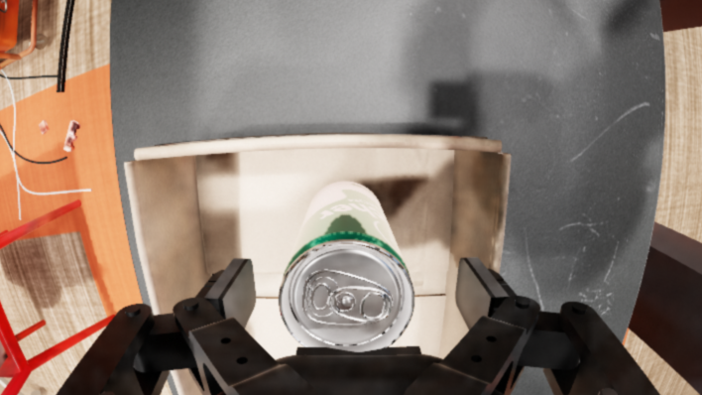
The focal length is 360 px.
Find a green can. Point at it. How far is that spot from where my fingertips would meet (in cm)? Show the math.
Where the fingertips would meet: pixel (355, 274), depth ≈ 15.3 cm
Green can: pixel (341, 242), depth ≈ 12.7 cm
Ahead = object depth − fingertip depth = 12.7 − 15.3 = -2.6 cm
Right of the fingertips ≈ -0.6 cm
Down from the fingertips ≈ -1.4 cm
Total distance = √(ahead² + right² + down²) = √((-2.6)² + (-0.6)² + (-1.4)²) = 3.0 cm
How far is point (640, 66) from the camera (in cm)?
22.7
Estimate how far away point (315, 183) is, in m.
0.247
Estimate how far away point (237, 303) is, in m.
0.124
